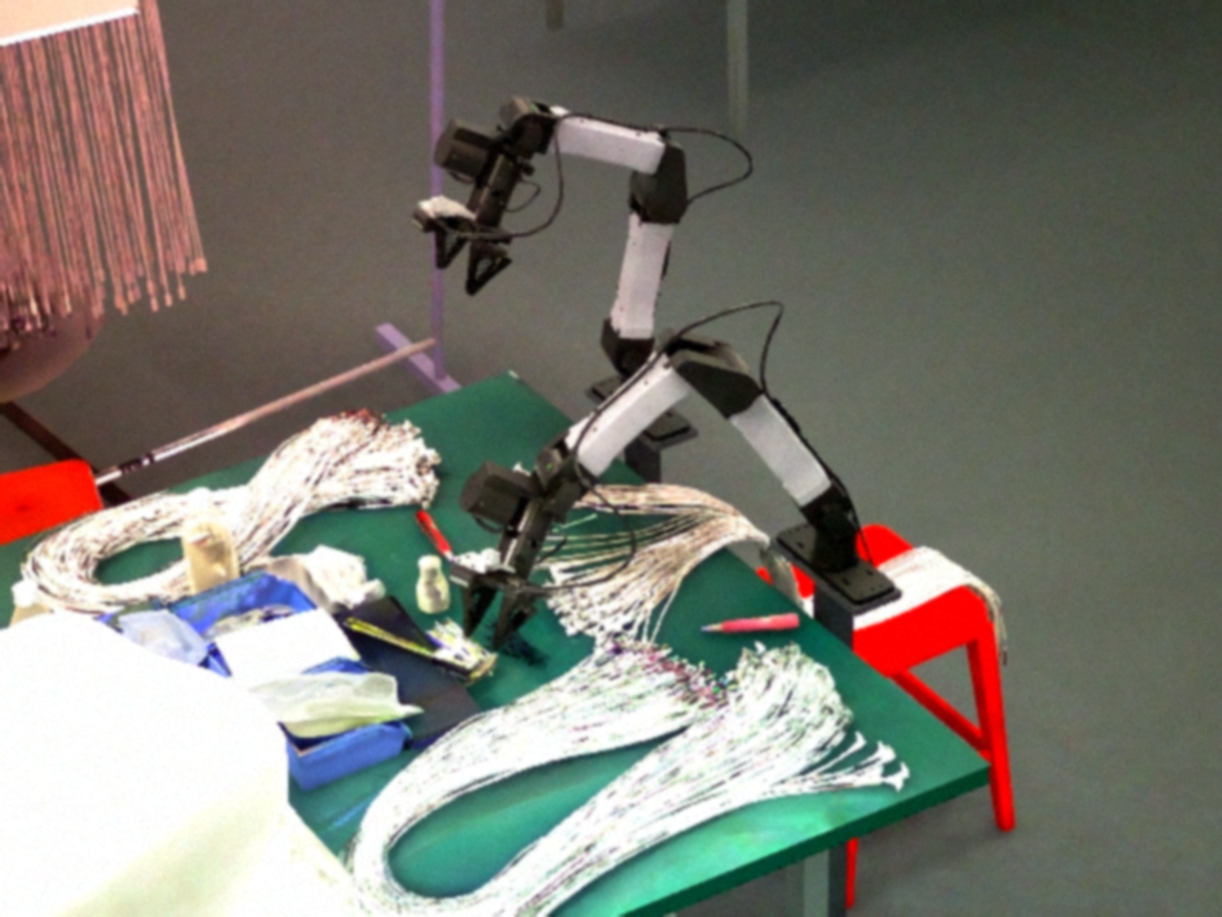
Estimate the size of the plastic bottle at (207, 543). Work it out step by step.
True size ≈ 10.9 cm
Opposite edges: (201, 512), (215, 586)
Size in the image = √((215 - 201)² + (586 - 512)²) = 75 px
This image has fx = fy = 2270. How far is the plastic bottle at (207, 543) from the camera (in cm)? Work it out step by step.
Distance from the camera = focal length × true size / size in the image = 2270 × 10.9 / 75 = 329.9 cm
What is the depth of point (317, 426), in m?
3.528
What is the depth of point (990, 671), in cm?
368.4
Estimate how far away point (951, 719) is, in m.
3.868
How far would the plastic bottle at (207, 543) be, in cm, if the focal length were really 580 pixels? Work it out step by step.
Distance from the camera = focal length × true size / size in the image = 580 × 10.9 / 75 = 84.3 cm
